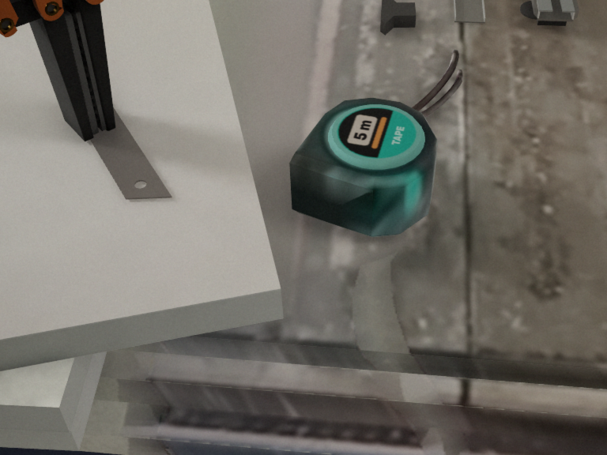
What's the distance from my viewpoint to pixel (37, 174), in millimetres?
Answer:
Close to 393 mm.
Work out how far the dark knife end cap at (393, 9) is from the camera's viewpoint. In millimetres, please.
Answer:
It's roughly 560 mm from the lens.
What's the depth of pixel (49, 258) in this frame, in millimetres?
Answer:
The camera is 358 mm from pixel (49, 258).
